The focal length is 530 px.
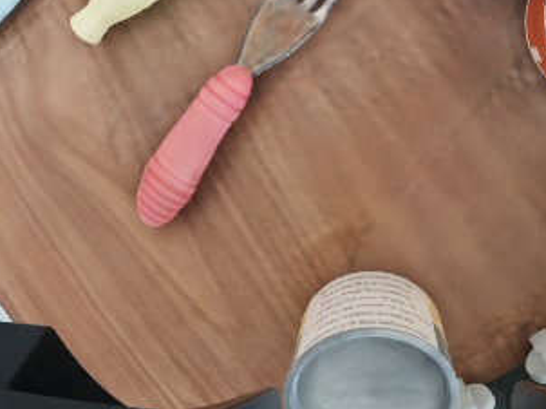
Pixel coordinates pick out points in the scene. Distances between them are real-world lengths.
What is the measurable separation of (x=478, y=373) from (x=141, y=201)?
6.97 inches

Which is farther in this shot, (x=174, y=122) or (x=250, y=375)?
(x=250, y=375)

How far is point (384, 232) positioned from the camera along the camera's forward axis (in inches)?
8.85

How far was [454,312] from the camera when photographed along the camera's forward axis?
0.228 metres

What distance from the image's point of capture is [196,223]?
0.787 feet

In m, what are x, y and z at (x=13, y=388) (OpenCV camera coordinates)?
(-0.030, 0.020, 0.053)

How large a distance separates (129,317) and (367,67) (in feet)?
0.548

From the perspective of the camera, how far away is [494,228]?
21.5 centimetres

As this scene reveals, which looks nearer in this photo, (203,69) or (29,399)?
(29,399)

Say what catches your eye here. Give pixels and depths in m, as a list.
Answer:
- red handled fork [187,152]: 0.215 m

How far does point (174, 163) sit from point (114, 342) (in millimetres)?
110

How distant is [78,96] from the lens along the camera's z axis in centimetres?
23.5

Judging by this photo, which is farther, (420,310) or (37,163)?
(37,163)

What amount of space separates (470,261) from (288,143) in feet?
0.313

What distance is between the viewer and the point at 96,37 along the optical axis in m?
0.211

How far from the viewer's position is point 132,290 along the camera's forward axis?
256mm

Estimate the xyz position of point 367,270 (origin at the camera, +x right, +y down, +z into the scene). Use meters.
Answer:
(0.042, 0.029, 0.231)

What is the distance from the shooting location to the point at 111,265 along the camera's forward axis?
0.254 m
